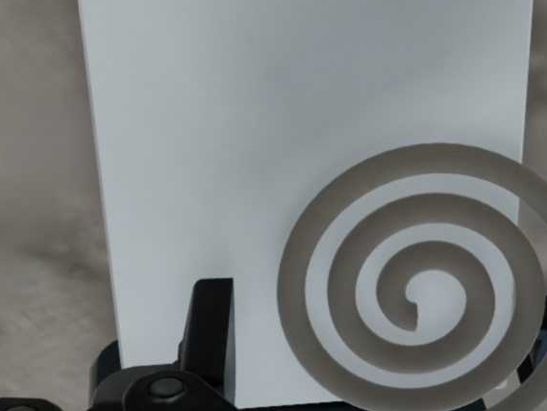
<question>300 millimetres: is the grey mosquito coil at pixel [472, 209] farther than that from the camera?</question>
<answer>no</answer>
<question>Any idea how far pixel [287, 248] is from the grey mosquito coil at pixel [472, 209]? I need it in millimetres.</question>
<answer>34 millimetres</answer>
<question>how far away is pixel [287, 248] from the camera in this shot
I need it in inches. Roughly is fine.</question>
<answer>6 inches</answer>
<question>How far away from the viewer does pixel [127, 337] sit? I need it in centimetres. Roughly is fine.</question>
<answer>17 centimetres</answer>
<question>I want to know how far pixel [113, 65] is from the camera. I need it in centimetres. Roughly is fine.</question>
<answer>15 centimetres</answer>
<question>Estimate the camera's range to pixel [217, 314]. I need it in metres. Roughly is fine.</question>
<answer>0.14 metres</answer>
